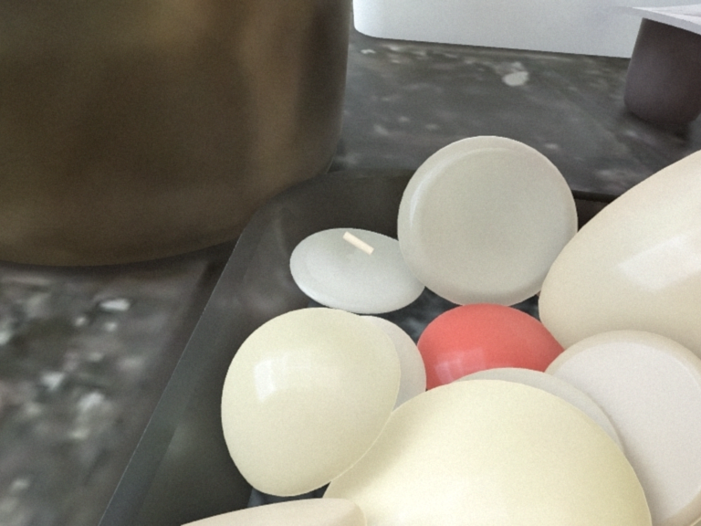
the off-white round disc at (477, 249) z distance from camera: 5.7 in
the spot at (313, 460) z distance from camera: 3.8 in
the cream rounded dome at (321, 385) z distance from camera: 3.9 in
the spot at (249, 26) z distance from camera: 5.5 in
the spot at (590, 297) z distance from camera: 4.9 in
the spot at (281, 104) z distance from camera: 6.3 in
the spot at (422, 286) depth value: 6.0 in
